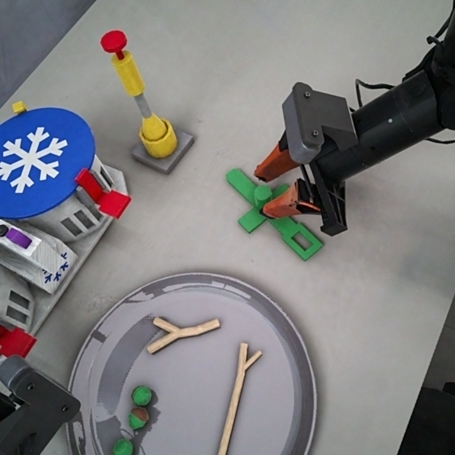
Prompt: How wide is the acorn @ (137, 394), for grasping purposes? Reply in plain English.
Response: Around 20 millimeters, I'd say.

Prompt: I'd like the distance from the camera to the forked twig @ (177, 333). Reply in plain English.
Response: I'd say 496 millimeters.

